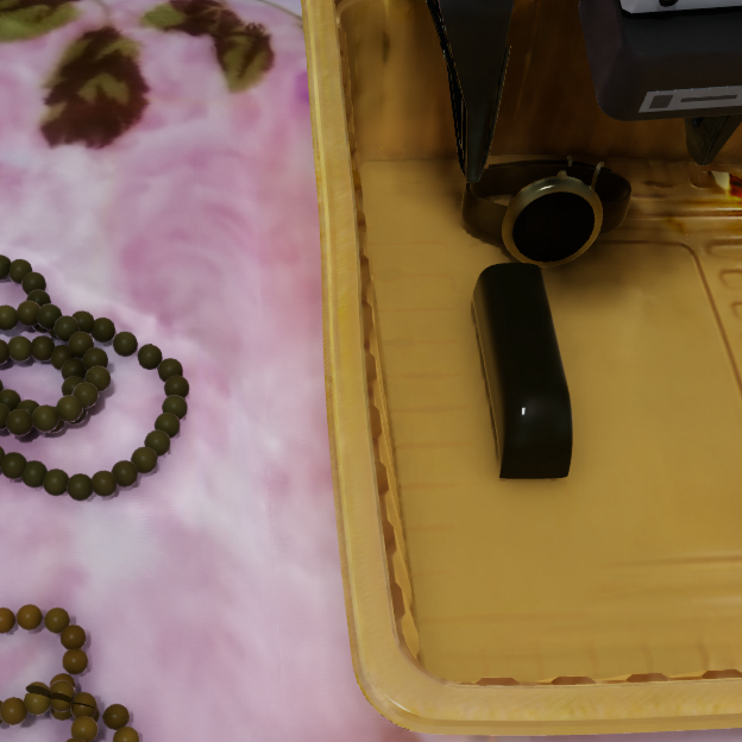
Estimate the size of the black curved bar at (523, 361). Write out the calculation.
True size ≈ 7.5 cm
Opposite edges: (508, 262), (541, 479)
Size in pixels = sqrt((541 - 508)^2 + (479 - 262)^2) = 219 px
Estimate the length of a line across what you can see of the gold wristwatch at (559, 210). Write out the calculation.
True size ≈ 5.8 cm
Opposite edges: (465, 221), (630, 202)
Size in pixels = sqrt((630 - 465)^2 + (221 - 202)^2) = 166 px
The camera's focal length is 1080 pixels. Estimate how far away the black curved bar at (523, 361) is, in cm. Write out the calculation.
Depth = focal length * true size / size in pixels = 1080 * 7.5 / 219 = 37.0 cm
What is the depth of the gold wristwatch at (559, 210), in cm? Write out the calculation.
Depth = focal length * true size / size in pixels = 1080 * 5.8 / 166 = 37.7 cm
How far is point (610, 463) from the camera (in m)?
0.353
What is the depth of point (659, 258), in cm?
39.9
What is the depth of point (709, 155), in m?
0.362
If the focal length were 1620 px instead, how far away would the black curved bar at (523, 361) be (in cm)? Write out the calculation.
Depth = focal length * true size / size in pixels = 1620 * 7.5 / 219 = 55.5 cm
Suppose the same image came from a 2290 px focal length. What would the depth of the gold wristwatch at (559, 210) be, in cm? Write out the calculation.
Depth = focal length * true size / size in pixels = 2290 * 5.8 / 166 = 80.0 cm
